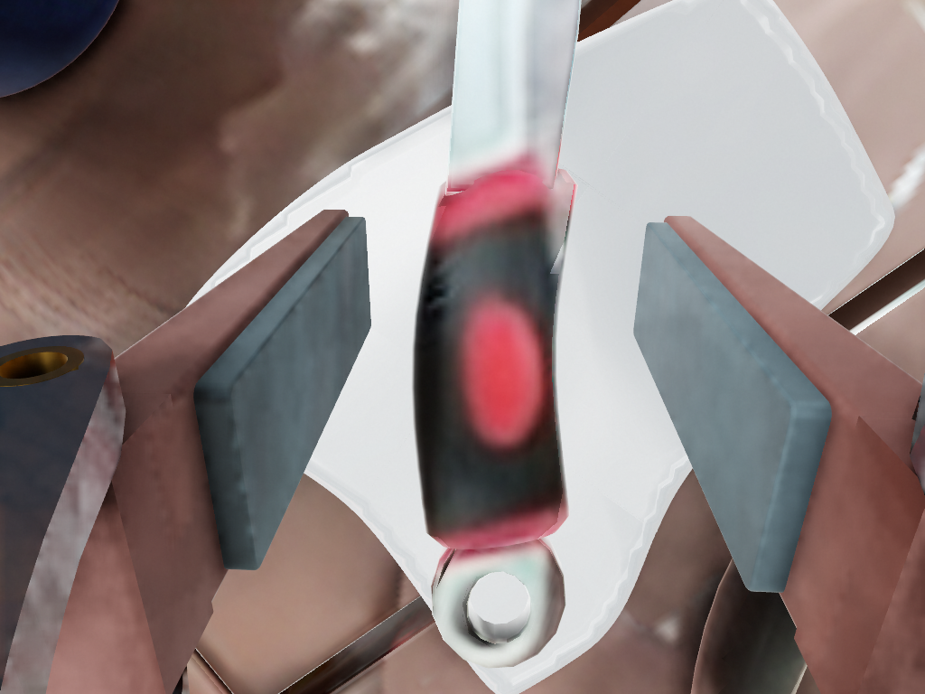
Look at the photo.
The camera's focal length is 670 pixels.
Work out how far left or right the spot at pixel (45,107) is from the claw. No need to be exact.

8 cm to the left

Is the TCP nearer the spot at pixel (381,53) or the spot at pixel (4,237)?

the spot at pixel (381,53)

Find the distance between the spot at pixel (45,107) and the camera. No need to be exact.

12 cm

